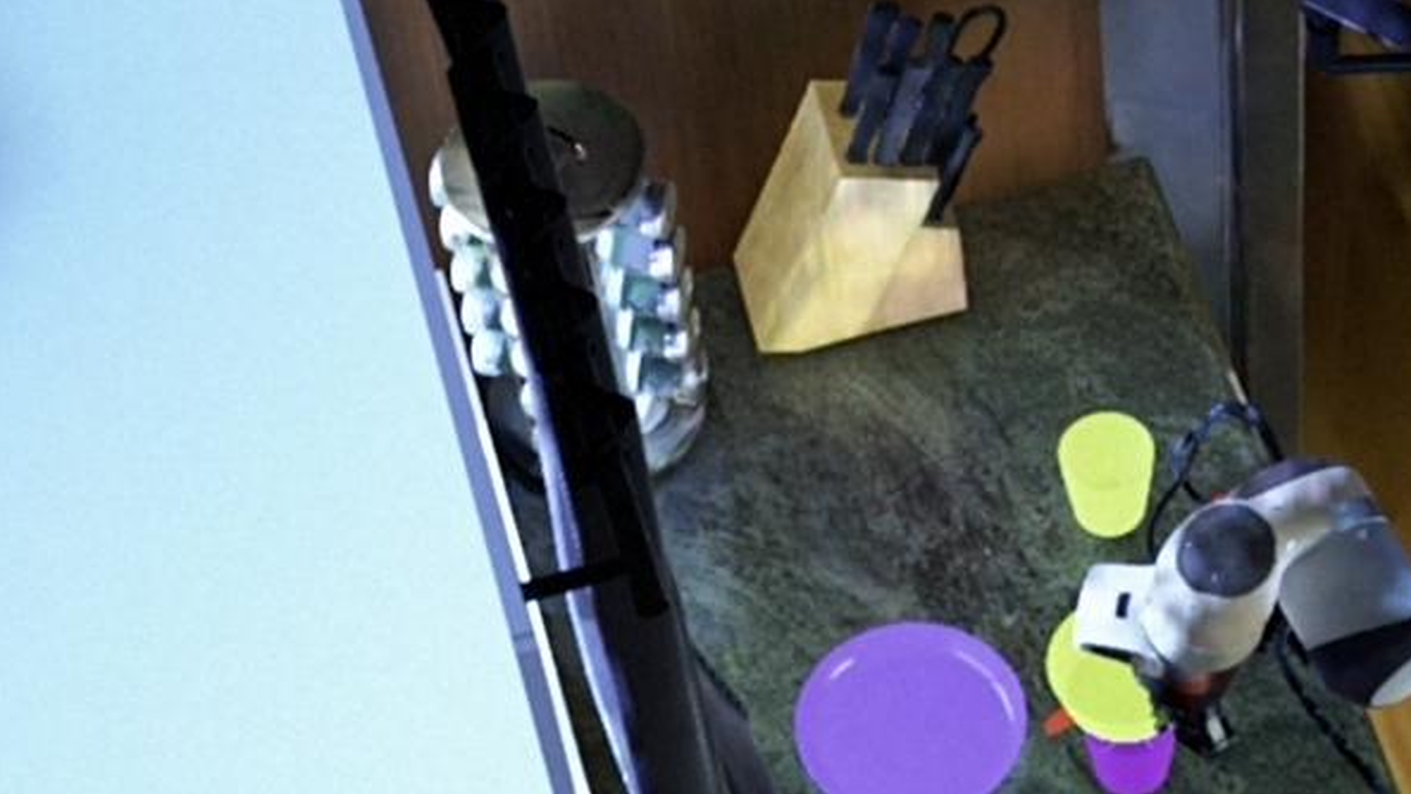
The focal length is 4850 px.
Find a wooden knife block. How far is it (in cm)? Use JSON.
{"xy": [813, 244], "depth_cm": 395.9}
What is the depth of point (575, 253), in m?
2.660
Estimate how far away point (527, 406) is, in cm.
391.7
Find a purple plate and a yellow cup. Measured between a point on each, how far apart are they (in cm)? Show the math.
Purple plate: at (868, 737), depth ≈ 389.0 cm
Yellow cup: at (1111, 451), depth ≈ 397.1 cm
Difference in the image plane ≈ 30.8 cm
Depth difference = 397.1 - 389.0 = 8.1 cm
Distance = √(difference in the image plane² + depth difference²) = √(30.8² + 8.1²) = 31.8 cm
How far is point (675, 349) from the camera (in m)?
3.926
